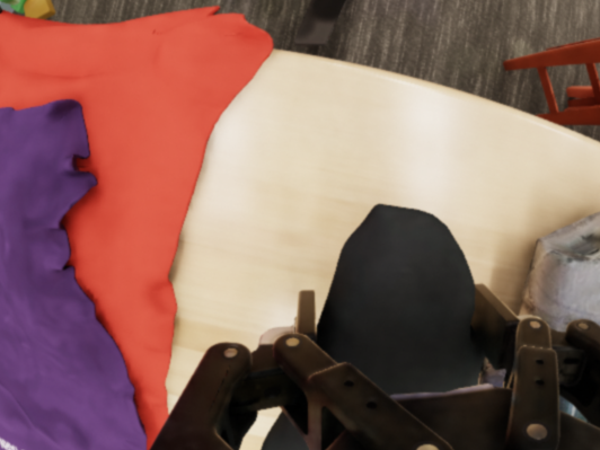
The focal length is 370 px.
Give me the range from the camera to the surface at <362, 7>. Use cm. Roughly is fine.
106 centimeters

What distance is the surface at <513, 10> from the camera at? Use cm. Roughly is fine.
101 centimeters

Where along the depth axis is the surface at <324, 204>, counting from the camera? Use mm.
222 millimeters

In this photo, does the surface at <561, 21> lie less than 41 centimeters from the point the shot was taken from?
no

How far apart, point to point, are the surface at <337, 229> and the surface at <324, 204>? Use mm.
18 millimeters

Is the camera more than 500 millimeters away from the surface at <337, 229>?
no

